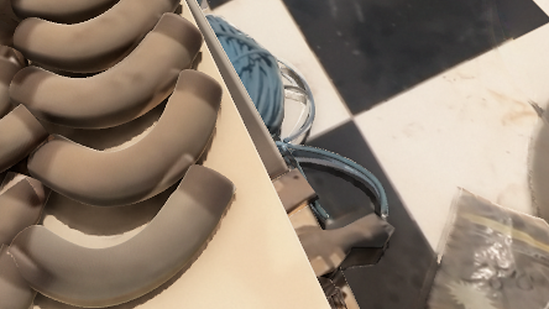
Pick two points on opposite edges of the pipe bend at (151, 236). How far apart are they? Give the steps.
Real size ≈ 13.7 cm
Edge pixels: (27, 283), (226, 208)
Size in the image = sqrt((226 - 27)^2 + (283 - 208)^2) = 213 px
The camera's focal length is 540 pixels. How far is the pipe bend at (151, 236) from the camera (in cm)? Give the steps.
Depth = focal length * real size / size in the image = 540 * 13.7 / 213 = 34.7 cm
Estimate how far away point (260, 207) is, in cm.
35.5
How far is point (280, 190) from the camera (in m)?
0.947
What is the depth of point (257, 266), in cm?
33.7
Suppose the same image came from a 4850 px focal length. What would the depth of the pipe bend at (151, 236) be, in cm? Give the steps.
Depth = focal length * real size / size in the image = 4850 * 13.7 / 213 = 311.9 cm
